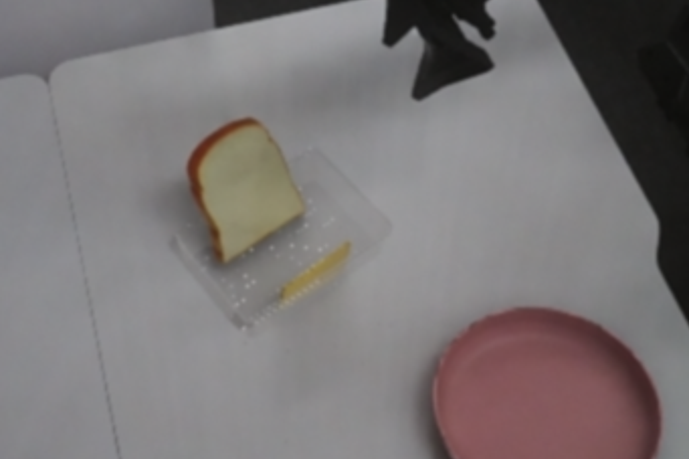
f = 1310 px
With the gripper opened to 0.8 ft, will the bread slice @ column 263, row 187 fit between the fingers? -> yes
